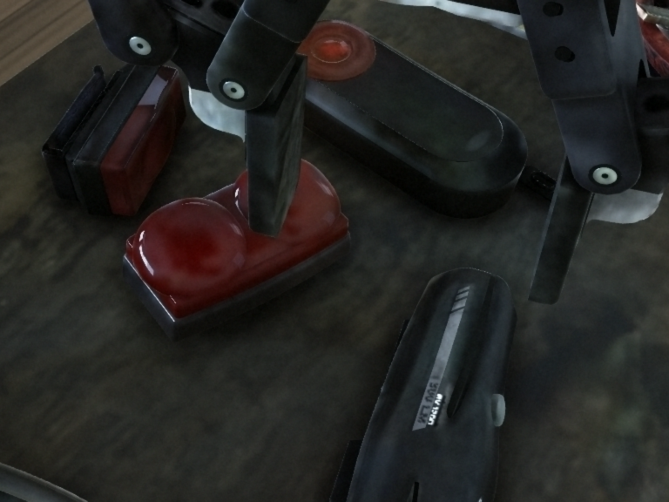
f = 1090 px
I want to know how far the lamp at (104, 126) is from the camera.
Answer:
about 0.348 metres
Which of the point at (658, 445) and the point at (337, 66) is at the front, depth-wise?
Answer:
the point at (658, 445)
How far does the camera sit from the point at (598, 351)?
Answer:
about 0.335 metres
